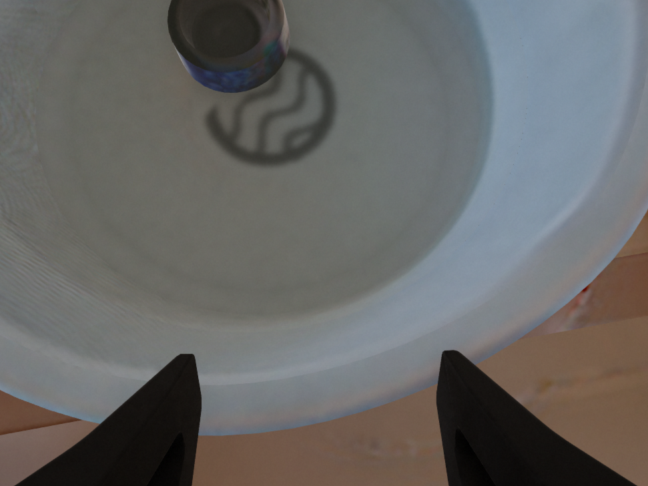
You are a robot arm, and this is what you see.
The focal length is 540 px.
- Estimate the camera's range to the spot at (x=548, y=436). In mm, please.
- It's about 73 mm away.
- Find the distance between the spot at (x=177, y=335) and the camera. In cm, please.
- Approximately 18 cm.
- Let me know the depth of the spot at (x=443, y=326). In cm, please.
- Its depth is about 14 cm.
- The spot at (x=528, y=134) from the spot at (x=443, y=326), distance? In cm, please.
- That's roughly 10 cm.
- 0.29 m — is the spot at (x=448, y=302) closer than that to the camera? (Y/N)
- Y
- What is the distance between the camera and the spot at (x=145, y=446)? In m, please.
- It's roughly 0.08 m from the lens.
